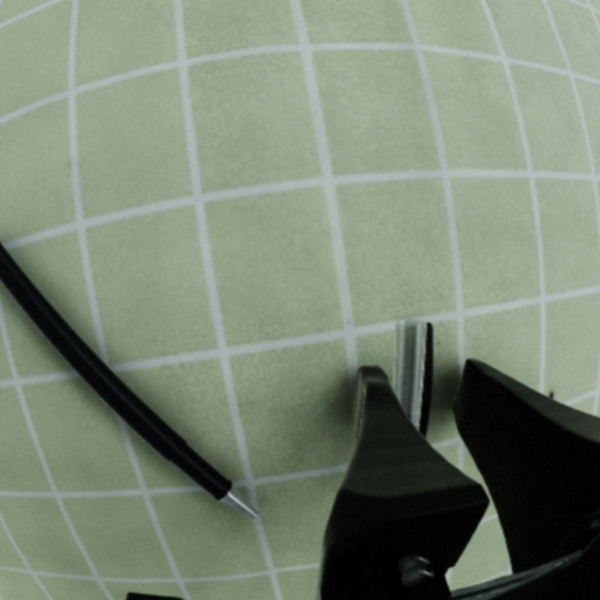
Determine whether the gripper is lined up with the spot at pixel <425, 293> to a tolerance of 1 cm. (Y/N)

N

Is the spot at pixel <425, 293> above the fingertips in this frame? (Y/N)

Y.

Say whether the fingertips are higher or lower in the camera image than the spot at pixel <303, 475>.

The fingertips are higher in the camera image.

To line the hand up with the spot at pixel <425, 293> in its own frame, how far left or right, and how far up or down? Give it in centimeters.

Move 0.2 cm to the right and 2.8 cm up.

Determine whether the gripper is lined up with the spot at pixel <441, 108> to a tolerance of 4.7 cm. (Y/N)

N

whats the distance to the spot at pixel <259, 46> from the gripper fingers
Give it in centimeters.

My estimate: 12.2 cm.

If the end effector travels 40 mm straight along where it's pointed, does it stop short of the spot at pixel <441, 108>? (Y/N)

N

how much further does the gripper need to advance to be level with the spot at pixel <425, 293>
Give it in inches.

0.4 in in the pointing direction.

